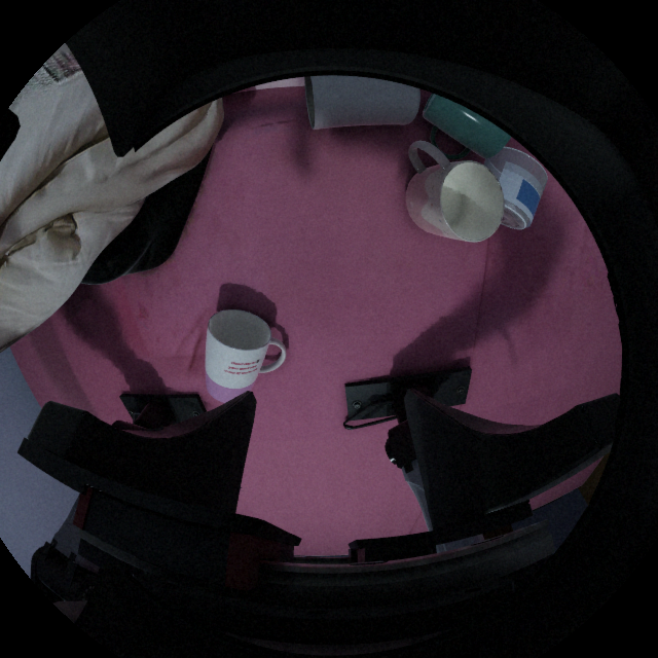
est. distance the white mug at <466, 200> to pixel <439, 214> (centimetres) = 11
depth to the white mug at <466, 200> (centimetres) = 28
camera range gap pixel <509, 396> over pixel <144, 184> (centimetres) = 25
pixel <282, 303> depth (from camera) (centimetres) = 35
